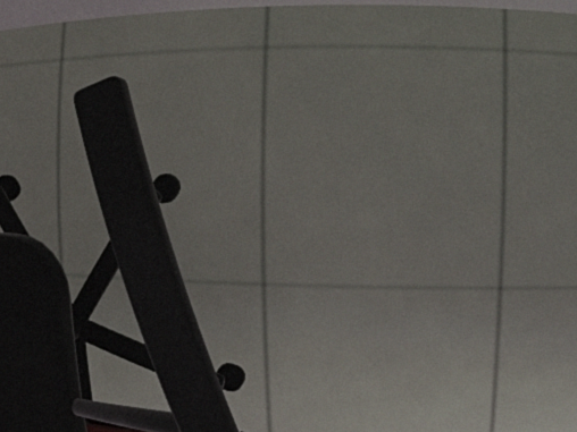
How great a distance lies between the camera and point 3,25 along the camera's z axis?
303 mm

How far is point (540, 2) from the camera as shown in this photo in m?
0.246

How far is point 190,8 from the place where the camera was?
28.8 cm

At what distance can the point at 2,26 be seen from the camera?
0.305 meters
